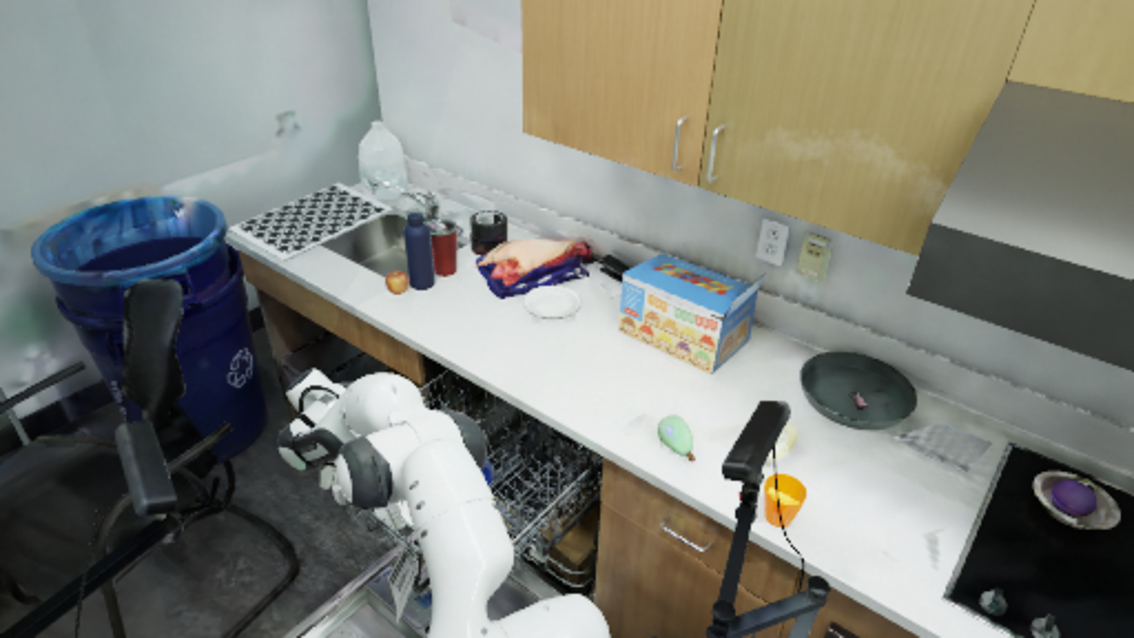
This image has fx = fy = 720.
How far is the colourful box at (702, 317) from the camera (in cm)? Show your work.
Real size ~ 32.8 cm
Opposite edges: (620, 302), (750, 326)
Size in the image = sqrt((750 - 620)**2 + (326 - 302)**2) = 132 px
Depth = focal length * real size / size in the image = 720 * 32.8 / 132 = 178.9 cm
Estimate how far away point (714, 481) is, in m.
1.457
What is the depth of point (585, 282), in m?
2.080
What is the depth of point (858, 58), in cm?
114.5
